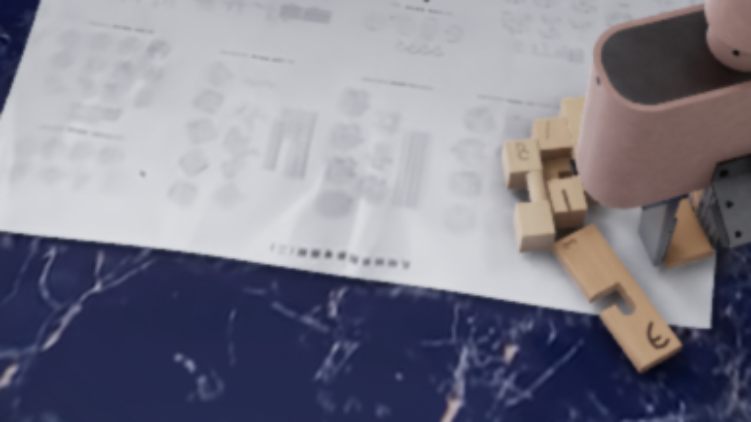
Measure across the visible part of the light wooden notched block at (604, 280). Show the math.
Physical size ≈ 9.2 cm
Opposite edges: (571, 233), (662, 361)
Apparent size = √((662 − 571)² + (361 − 233)²) = 157 px
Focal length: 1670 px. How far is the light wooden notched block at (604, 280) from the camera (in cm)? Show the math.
Distance from the camera = focal length × physical size / apparent size = 1670 × 9.2 / 157 = 97.9 cm
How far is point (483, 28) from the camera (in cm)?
103.8
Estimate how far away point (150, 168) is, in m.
0.957
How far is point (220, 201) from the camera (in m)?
0.951
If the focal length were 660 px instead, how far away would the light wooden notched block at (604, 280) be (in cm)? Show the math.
Distance from the camera = focal length × physical size / apparent size = 660 × 9.2 / 157 = 38.7 cm
